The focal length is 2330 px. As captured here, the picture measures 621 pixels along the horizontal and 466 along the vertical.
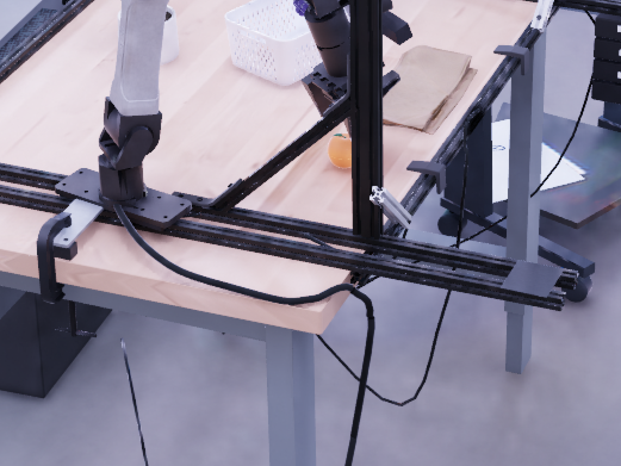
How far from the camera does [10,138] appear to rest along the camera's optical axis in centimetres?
356.4

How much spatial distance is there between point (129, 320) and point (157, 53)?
149.6 cm

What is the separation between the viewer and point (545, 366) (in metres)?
4.493

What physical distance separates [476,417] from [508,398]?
0.289 feet

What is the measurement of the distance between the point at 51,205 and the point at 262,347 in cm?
126.5

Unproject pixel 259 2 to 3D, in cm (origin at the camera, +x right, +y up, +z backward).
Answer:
(-8.3, 37.3, -378.0)

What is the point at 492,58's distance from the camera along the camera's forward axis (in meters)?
3.770

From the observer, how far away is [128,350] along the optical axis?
4.565 m

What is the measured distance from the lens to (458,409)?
14.359ft

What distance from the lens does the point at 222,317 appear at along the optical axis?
322.5cm

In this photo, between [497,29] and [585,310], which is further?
[585,310]

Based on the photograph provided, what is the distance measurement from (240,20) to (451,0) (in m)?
0.411

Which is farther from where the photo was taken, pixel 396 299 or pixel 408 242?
pixel 396 299

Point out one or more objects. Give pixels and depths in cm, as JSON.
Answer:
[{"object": "folded olive brown cloth", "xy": [426, 95], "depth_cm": 364.3}]

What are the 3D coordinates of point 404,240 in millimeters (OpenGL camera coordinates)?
(131, -10, -3251)

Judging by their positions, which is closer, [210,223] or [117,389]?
[210,223]

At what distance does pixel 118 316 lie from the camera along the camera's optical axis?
467.2 cm

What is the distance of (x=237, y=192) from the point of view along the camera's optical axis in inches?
129.98
